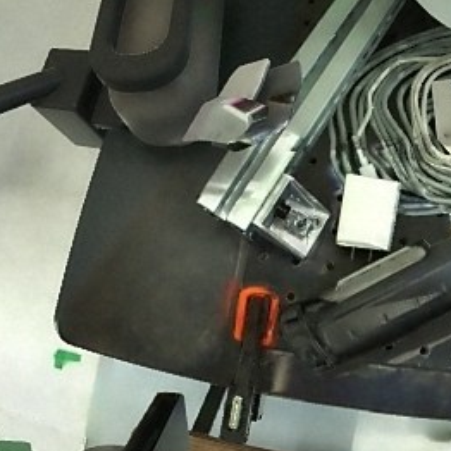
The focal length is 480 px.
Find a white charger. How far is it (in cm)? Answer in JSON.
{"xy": [367, 212], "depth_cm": 32.0}
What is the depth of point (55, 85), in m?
0.349
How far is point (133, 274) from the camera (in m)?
0.353
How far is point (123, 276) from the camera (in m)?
0.353
